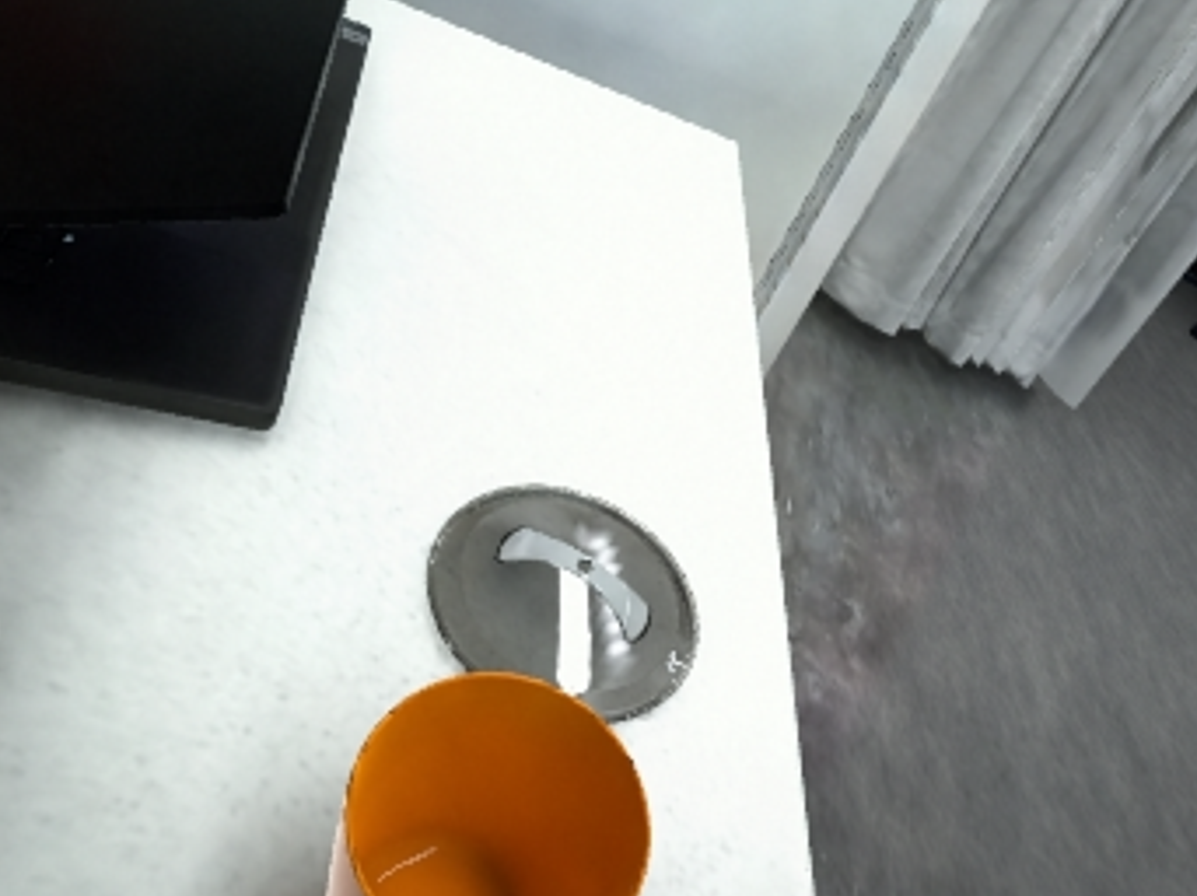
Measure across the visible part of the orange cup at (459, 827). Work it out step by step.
Actual size ≈ 7.9 cm
Edges: (336, 827), (650, 827)
Size in the image = 650 - 336 = 314 px
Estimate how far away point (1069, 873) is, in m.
1.601
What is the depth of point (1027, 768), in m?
1.728
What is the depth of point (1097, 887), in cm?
160.5
